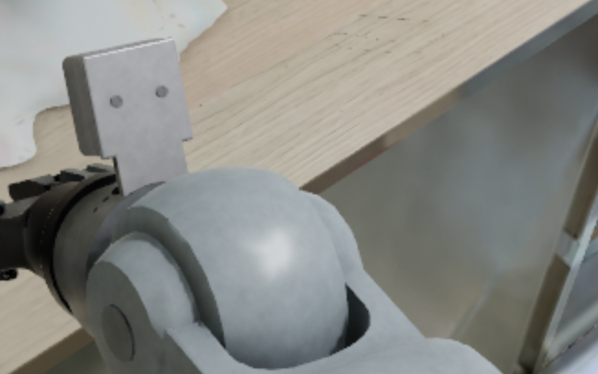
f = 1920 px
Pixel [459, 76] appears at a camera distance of 1.4 m.
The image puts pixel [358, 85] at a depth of 1.3 m.
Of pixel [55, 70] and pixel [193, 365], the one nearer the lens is pixel [193, 365].
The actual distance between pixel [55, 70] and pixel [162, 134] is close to 0.5 m.
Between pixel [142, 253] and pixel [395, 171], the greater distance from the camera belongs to pixel [395, 171].
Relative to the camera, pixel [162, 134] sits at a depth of 0.8 m.
